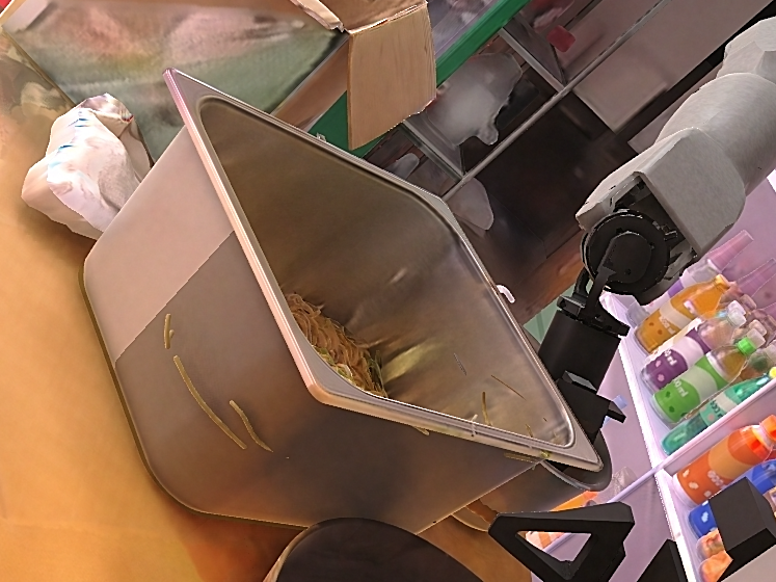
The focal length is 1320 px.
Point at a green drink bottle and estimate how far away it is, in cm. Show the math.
Location: (676, 401)
Edges: (658, 413), (753, 342)
Apparent size = sqrt((753 - 658)^2 + (413 - 342)^2) = 119 px
Physical size: about 21.3 cm
Depth = focal length * physical size / apparent size = 1320 * 21.3 / 119 = 236.3 cm
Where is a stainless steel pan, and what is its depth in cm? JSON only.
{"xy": [233, 252], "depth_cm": 77.6}
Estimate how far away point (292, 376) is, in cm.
73.2
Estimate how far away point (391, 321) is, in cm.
105.3
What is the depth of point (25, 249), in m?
0.867
